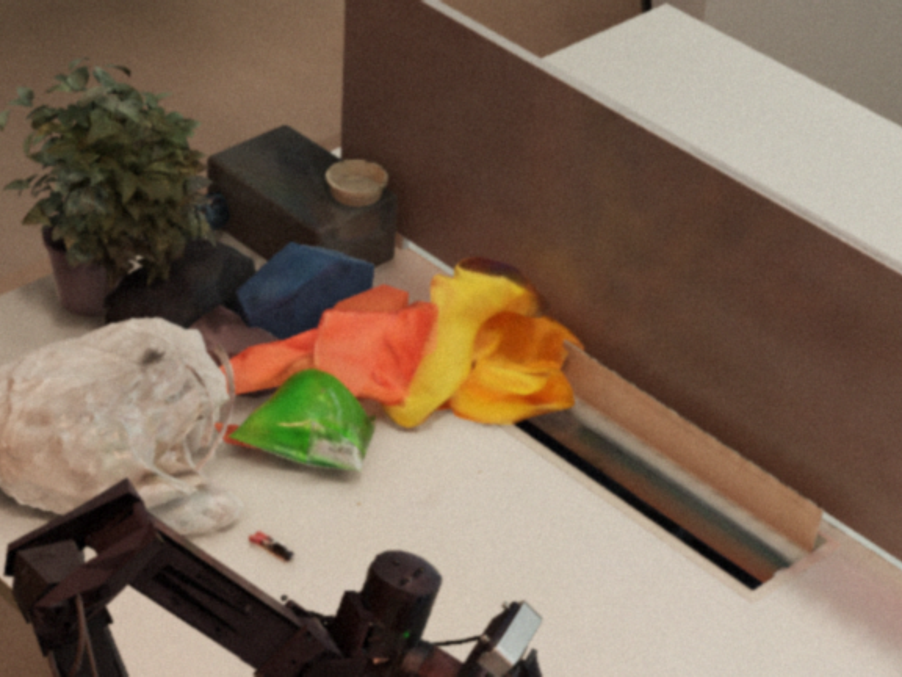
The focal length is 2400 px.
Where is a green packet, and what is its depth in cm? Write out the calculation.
Position in the image: (340, 423)
Edge pixels: (266, 401), (372, 438)
Apparent size = √((372 − 266)² + (438 − 401)²) = 112 px
True size ≈ 11.8 cm
Depth = focal length × true size ÷ apparent size = 2400 × 11.8 ÷ 112 = 252.9 cm
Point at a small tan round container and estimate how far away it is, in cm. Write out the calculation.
Position in the image: (368, 187)
Edge pixels: (327, 183), (386, 183)
Apparent size = 386 − 327 = 59 px
True size ≈ 7.0 cm
Depth = focal length × true size ÷ apparent size = 2400 × 7.0 ÷ 59 = 284.7 cm
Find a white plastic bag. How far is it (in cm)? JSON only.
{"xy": [146, 373], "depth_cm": 242.3}
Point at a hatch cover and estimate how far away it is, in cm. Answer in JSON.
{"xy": [616, 406], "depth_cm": 261.1}
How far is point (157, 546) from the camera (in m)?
1.781
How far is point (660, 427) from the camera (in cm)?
257.1
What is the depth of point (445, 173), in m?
2.731
